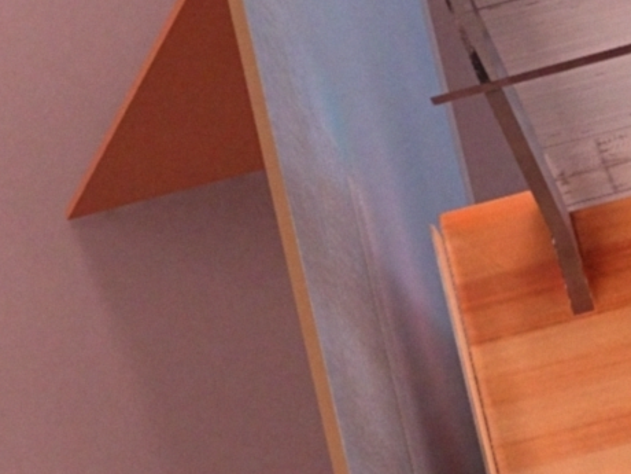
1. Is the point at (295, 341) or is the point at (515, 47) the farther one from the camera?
The point at (295, 341).
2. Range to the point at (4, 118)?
225 cm.
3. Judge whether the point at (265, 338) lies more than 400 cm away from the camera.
No.
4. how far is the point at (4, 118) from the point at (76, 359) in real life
16 cm.
